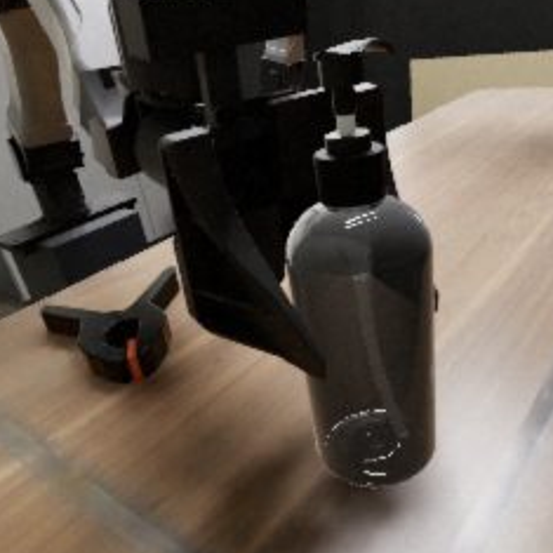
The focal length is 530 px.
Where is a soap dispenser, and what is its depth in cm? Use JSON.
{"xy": [387, 441], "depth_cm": 26.0}
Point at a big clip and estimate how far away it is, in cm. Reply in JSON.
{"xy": [144, 358], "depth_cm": 38.9}
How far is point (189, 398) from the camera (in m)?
0.369
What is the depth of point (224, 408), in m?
0.355
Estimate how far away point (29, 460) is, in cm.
33.5
